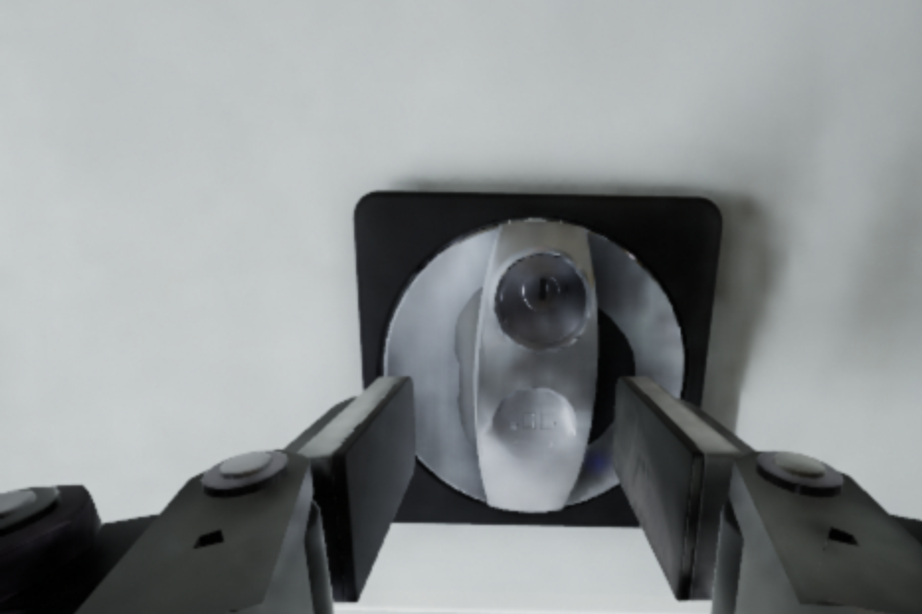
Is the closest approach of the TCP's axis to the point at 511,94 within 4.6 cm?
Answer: no
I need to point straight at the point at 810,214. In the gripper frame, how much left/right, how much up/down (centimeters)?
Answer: Move the gripper 7.1 cm to the right and 4.5 cm up.
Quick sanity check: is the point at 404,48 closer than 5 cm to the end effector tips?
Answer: no
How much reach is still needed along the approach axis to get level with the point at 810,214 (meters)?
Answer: 0.018 m more.
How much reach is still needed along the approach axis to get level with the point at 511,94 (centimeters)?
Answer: Something like 1.9 cm.
